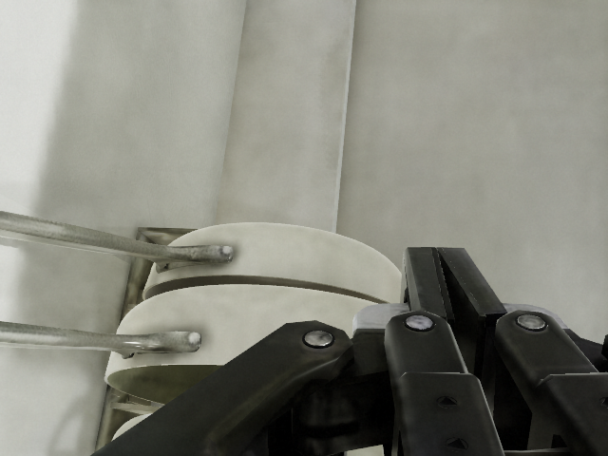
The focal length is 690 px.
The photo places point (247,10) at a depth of 97 centimeters.
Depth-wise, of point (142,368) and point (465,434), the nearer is point (465,434).
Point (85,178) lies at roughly 59 centimeters from the camera.
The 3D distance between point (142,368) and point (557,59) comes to 61 centimeters.
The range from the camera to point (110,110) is 63 centimeters.
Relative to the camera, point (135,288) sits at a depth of 67 centimeters.
